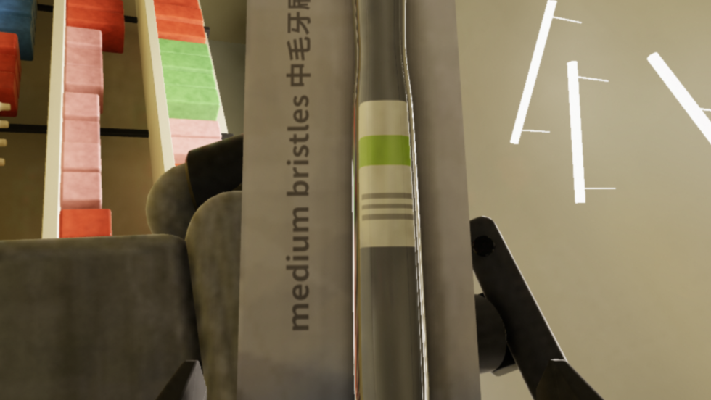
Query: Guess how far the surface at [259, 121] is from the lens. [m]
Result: 0.126 metres
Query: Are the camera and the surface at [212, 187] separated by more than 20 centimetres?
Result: yep
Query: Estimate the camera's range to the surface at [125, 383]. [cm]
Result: 24.3 centimetres
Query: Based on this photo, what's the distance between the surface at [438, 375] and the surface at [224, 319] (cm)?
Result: 16.9 centimetres
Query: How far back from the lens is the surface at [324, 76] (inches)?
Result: 5.1 inches
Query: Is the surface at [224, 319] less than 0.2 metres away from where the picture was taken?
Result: nope
